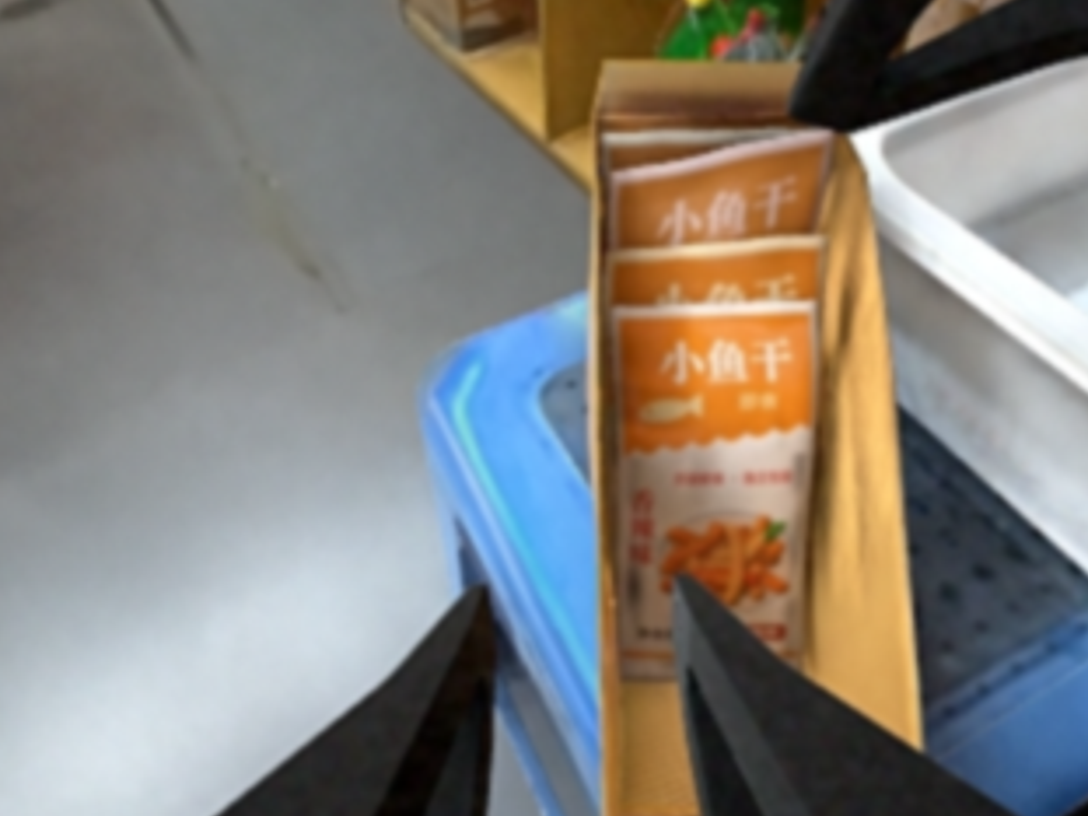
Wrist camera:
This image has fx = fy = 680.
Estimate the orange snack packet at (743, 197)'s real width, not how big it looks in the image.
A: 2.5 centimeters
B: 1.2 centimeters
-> A
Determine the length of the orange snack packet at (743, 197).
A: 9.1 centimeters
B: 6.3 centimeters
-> B
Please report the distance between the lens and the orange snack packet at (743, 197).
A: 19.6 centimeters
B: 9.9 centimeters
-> A
